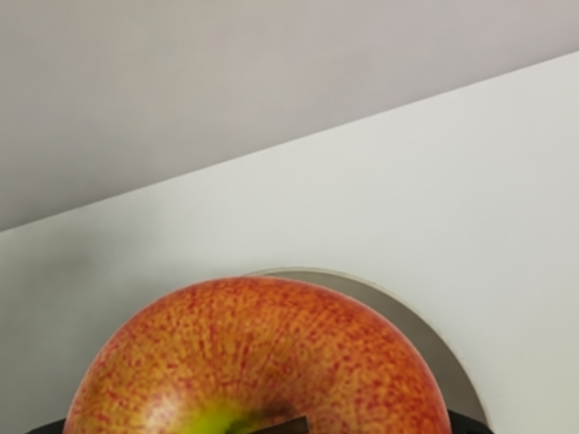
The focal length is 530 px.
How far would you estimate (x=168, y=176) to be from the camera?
0.839ft

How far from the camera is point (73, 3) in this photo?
0.164 metres

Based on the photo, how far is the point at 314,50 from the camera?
0.216 metres

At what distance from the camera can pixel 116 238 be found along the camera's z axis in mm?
241

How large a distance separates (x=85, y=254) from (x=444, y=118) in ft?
0.600

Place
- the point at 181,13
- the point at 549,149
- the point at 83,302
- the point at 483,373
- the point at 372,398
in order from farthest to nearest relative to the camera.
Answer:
1. the point at 549,149
2. the point at 83,302
3. the point at 483,373
4. the point at 181,13
5. the point at 372,398

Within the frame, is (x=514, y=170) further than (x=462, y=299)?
Yes

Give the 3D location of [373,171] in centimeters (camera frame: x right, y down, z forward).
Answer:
(4.0, -2.2, 25.1)

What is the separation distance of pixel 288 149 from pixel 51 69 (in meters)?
0.112

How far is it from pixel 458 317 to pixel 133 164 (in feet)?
0.510

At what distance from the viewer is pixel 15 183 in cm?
22.4

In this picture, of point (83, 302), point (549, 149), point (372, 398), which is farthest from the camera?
point (549, 149)

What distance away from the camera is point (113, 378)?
0.095 m

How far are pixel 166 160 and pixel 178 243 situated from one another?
39 mm

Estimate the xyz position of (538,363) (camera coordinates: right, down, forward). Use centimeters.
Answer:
(9.9, 5.8, 20.5)

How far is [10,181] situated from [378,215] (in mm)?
157

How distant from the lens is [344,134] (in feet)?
0.859

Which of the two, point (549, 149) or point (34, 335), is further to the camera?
point (549, 149)

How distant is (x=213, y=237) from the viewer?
23.9 centimetres

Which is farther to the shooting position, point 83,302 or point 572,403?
point 83,302

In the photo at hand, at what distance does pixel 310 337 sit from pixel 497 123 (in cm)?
20.7

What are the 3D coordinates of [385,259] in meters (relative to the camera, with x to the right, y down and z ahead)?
(0.042, 0.019, 0.229)

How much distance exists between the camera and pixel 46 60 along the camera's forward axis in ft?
0.586
